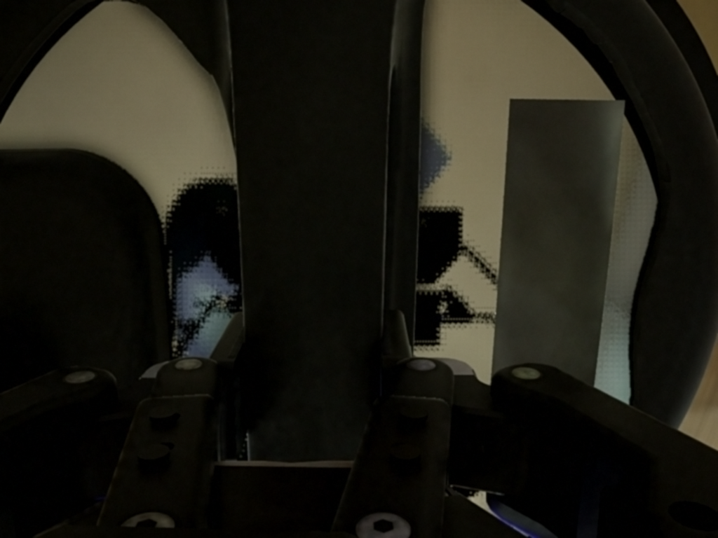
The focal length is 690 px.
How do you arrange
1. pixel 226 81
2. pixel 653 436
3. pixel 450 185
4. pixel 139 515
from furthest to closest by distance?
pixel 450 185, pixel 226 81, pixel 653 436, pixel 139 515

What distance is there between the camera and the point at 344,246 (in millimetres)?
144

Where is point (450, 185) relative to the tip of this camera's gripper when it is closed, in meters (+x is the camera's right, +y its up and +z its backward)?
(0.036, 0.044, -0.018)

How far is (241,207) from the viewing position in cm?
14.4

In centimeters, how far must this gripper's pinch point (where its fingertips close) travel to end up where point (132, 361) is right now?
5.7

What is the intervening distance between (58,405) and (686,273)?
171 millimetres

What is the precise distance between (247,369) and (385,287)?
5.0 cm

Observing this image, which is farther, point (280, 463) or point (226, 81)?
point (226, 81)

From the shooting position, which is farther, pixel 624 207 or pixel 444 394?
pixel 624 207

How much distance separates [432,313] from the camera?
20.2 cm

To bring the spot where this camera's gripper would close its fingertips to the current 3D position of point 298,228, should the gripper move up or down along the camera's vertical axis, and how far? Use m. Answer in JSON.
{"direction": "up", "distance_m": 0.029}

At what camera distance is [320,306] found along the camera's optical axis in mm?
145

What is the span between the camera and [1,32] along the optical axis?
184mm

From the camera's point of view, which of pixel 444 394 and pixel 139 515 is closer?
pixel 139 515

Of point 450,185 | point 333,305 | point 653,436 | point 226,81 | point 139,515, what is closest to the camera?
point 139,515

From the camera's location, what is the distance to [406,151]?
18.2 centimetres

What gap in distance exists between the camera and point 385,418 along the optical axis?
0.099 m

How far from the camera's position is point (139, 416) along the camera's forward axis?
3.92 inches

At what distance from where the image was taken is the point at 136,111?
18.9cm

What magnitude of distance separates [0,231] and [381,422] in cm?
13.2

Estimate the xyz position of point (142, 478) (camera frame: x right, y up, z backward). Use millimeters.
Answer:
(-26, -25, -83)

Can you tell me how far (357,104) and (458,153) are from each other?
5.5 cm

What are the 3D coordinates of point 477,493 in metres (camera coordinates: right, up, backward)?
(0.038, -0.072, -0.221)

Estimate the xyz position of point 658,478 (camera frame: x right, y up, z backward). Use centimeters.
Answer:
(3.9, -2.7, -8.9)

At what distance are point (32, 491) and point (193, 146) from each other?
10.2 cm

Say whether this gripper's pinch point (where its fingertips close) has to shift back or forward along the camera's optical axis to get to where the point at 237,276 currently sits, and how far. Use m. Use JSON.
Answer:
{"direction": "forward", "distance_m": 0.023}

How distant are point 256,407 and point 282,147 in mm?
56
